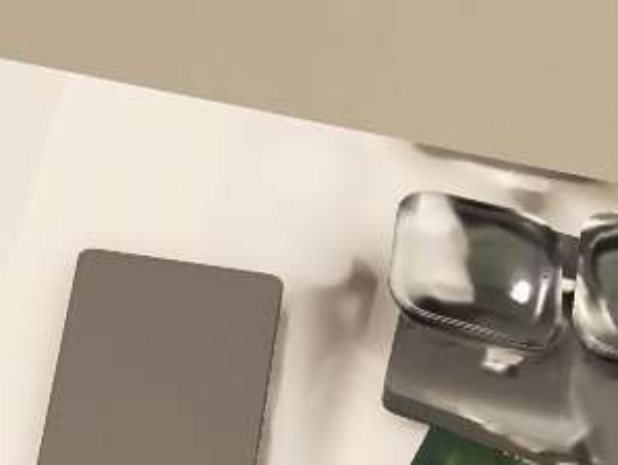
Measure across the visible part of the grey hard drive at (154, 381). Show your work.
Physical span ≈ 8.1 cm
Edge pixels: (56, 367), (267, 399)
Span in the image = √((267 - 56)² + (399 - 367)²) = 213 px
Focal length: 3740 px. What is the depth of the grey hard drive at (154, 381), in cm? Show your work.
Distance = focal length · physical span / span in the image = 3740 · 8.1 / 213 = 142.2 cm
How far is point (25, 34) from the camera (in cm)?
271.9
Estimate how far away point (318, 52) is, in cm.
273.9
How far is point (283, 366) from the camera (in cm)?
144.6
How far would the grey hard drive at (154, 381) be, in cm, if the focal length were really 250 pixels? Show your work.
Distance = focal length · physical span / span in the image = 250 · 8.1 / 213 = 9.5 cm
